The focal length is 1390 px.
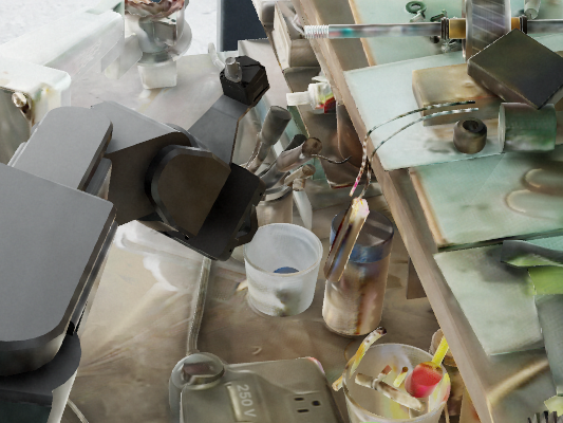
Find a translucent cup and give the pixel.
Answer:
(258, 257)

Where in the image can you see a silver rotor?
(493, 17)

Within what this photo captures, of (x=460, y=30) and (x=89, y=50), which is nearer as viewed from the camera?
(x=460, y=30)

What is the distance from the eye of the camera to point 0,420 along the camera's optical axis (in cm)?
60.2

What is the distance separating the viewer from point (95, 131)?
85.2 cm

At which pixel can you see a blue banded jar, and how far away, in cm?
(353, 306), 113.1 cm

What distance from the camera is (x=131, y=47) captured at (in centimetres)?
135.0

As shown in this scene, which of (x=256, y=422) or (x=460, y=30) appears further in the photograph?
(x=256, y=422)

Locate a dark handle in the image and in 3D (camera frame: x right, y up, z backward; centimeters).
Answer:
(523,252), at (11.8, -2.0, -67.5)

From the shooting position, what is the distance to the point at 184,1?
137.4 centimetres

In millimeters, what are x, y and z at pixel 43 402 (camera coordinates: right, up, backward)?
(-103, -83, -604)

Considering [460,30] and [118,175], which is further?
[118,175]

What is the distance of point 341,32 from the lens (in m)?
0.80

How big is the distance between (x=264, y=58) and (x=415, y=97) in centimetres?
65.4

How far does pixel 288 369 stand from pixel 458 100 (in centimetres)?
38.0

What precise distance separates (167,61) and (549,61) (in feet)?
2.24

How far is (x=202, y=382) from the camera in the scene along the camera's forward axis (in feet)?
3.47

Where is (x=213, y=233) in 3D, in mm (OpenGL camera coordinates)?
(-48, -15, -979)

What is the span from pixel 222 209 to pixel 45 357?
0.38 meters

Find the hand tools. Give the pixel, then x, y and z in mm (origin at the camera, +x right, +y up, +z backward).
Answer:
(295, 155), at (11, 45, -1125)

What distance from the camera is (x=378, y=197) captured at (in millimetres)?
1247

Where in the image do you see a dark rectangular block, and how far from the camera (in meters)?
(533,68), 0.752 meters

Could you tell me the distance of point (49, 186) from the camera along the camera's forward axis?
2.383 ft
